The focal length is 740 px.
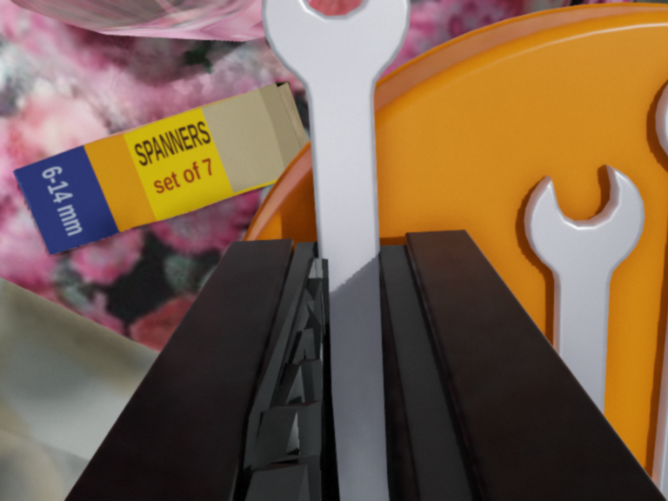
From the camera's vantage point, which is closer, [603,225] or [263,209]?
[603,225]

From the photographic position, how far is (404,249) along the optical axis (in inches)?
2.94

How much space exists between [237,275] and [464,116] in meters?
0.03

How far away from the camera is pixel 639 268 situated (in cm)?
8.6

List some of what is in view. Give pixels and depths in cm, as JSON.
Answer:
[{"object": "cardboard box", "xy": [87, 195], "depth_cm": 29.2}]

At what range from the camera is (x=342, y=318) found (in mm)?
77

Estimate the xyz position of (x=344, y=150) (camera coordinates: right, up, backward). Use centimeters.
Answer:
(0.1, 1.0, -7.1)

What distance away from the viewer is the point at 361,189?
7.2 centimetres

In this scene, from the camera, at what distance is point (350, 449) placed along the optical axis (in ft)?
0.27

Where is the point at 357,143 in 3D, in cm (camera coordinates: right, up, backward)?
(0.2, 1.0, -7.1)

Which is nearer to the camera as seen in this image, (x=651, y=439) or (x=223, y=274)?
(x=223, y=274)

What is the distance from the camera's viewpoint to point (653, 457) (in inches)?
3.67

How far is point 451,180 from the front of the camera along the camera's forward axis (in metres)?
0.08

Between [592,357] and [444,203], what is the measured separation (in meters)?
0.03

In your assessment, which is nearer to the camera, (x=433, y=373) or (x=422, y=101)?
(x=433, y=373)

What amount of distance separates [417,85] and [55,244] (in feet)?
0.81

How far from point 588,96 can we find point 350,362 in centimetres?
3.8

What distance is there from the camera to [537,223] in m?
0.08
